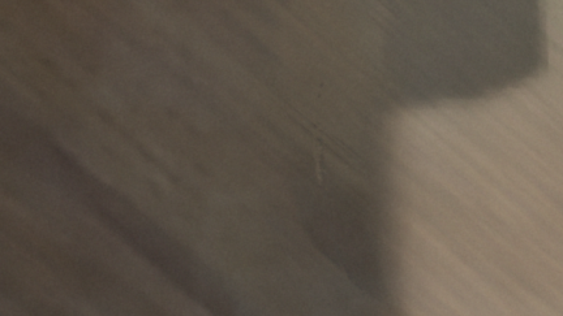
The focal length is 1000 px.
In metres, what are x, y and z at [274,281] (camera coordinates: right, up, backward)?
(-0.002, -0.028, -0.229)

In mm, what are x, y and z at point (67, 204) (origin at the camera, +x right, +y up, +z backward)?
(-47, -10, -220)

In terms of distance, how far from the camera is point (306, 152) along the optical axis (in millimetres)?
234

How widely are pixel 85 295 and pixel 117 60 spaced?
0.053 metres

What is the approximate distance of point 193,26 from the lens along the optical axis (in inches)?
9.10

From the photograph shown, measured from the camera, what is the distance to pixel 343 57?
0.239 meters

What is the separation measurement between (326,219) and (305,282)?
0.051 ft

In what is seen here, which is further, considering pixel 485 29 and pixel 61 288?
pixel 485 29

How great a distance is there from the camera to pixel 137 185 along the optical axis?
0.736 ft

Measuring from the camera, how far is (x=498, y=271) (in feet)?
0.795

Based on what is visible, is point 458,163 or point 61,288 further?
point 458,163

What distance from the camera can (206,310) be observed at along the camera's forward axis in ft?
0.739

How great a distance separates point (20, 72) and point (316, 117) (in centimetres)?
6.8

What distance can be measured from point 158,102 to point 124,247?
34 mm

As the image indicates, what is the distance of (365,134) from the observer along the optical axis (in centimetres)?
23.8

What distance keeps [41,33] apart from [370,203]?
8.6cm

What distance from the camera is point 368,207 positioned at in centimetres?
23.6

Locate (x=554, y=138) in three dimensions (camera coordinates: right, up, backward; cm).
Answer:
(6.8, 0.5, -24.9)

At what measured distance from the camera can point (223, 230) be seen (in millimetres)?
228

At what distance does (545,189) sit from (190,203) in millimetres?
88

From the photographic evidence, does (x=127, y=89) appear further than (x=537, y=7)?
No
